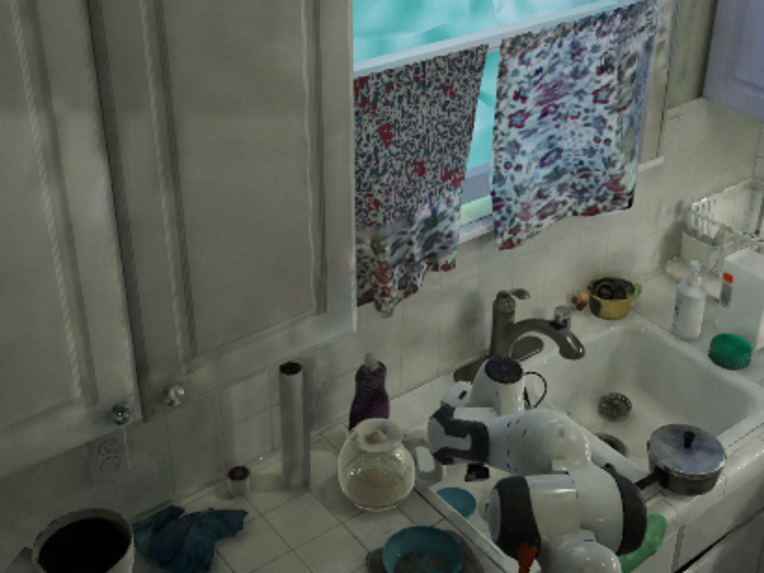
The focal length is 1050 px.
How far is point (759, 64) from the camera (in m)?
2.523
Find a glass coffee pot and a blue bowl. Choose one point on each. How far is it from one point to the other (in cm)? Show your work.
Glass coffee pot: at (370, 467), depth ≈ 198.8 cm
Blue bowl: at (398, 546), depth ≈ 192.9 cm
Offset in the image plane ≈ 14.0 cm
Depth offset = 198.8 - 192.9 = 5.9 cm
Straight-line distance = sqrt(offset in the image plane^2 + depth offset^2) = sqrt(14.0^2 + 5.9^2) = 15.2 cm
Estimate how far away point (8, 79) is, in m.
1.214
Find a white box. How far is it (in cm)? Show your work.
Position in the image: (759, 320)
Opposite edges: (742, 336), (760, 254)
Apparent size = sqrt((760 - 742)^2 + (336 - 254)^2) = 84 px
True size ≈ 20.5 cm
Distance from the camera = focal length * true size / apparent size = 1050 * 20.5 / 84 = 256.2 cm
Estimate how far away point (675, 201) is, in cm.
280.0
